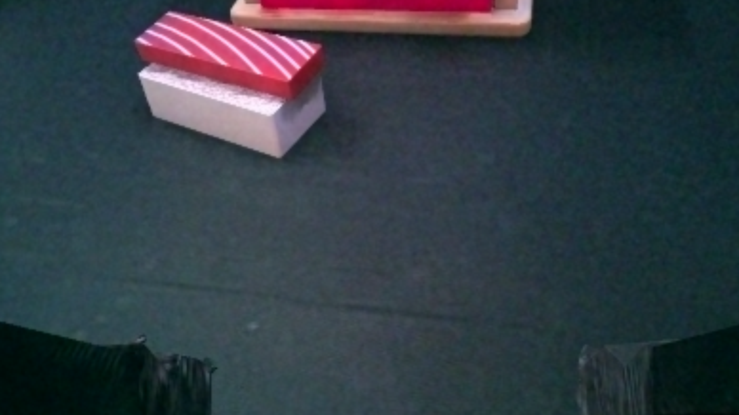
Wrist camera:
farther target (the surface at <389, 375>, the surface at <526, 149>):
The surface at <526, 149>
the surface at <364, 242> distance from viewpoint:
24.3 cm
the red block @ <254, 65> camera depth:
26.8 cm
nearest pick (the surface at <227, 410>, the surface at <639, 139>):
The surface at <227, 410>
range the surface at <364, 242> to the red block @ <254, 65>:
8.3 cm
